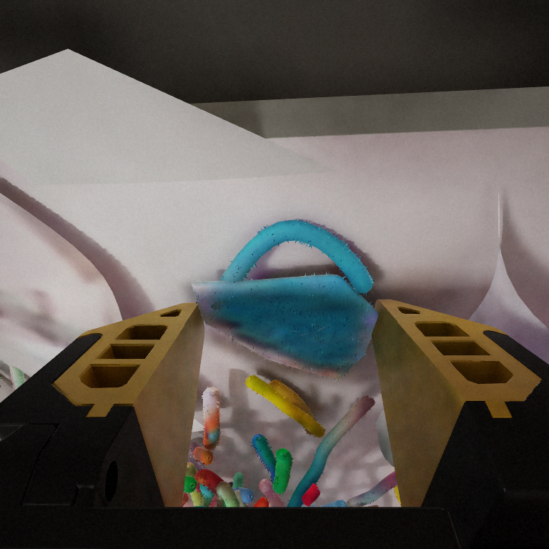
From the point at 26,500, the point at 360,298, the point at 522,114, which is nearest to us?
the point at 26,500

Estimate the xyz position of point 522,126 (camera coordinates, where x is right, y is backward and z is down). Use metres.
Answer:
(0.055, -0.098, -0.033)

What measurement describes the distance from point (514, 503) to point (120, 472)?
0.065 metres

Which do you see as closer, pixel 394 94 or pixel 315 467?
pixel 394 94

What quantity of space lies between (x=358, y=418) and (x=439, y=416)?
0.300 ft

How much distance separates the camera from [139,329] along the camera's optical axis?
0.394 ft

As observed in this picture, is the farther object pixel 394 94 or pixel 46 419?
pixel 394 94

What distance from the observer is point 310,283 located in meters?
0.125

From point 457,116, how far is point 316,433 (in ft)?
0.489

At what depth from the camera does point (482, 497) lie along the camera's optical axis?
7.5cm

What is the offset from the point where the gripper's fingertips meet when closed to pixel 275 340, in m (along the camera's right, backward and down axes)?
(-0.005, -0.006, 0.008)

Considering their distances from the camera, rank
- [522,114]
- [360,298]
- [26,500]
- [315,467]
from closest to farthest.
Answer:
[26,500] < [522,114] < [360,298] < [315,467]

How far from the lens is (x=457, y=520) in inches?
3.35

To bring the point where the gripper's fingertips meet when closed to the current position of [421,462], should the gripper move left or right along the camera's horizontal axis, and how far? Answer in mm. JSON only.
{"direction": "right", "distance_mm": 30}

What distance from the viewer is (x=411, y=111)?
0.345 feet

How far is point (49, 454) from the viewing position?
2.67 inches

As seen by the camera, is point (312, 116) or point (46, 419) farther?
point (312, 116)

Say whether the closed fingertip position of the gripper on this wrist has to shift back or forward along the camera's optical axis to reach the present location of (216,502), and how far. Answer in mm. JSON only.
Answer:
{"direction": "forward", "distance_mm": 47}

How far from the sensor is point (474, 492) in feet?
0.256

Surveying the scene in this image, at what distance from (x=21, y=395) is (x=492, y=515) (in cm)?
8.7

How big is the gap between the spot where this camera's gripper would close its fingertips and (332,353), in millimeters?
25

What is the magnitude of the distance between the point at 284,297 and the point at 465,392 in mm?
59

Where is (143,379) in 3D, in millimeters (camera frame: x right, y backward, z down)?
(-27, -90, 21)

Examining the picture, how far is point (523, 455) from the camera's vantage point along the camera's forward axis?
73 mm

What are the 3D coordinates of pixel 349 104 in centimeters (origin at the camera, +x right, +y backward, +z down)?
(1.9, -10.9, -4.2)

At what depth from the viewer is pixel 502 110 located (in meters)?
0.103
